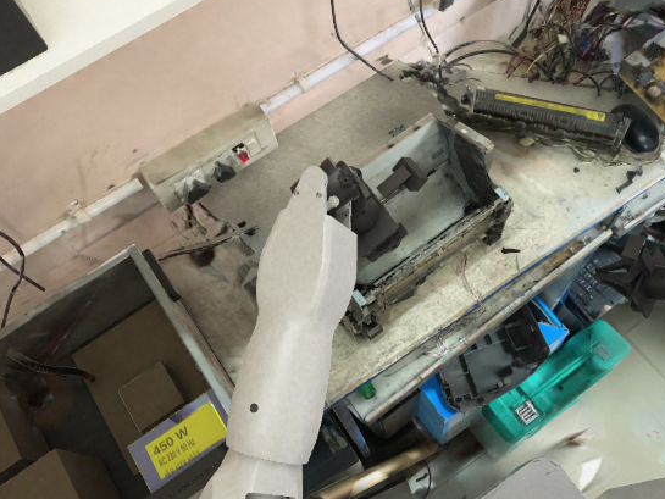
Checking: how far is the wall switchboard located at (173, 172) from my camera right now?
A) 1063 mm B) 2076 mm
Answer: A)
How do pixel (430, 261) and the teal plastic case located at (516, 420) compare, which is closer to the camera?
A) the teal plastic case located at (516, 420) B) pixel (430, 261)
Answer: B)
How far away from the viewer does pixel (530, 39) sit?
A) 323 mm B) 2478 mm C) 638 mm D) 1257 mm
Answer: D)
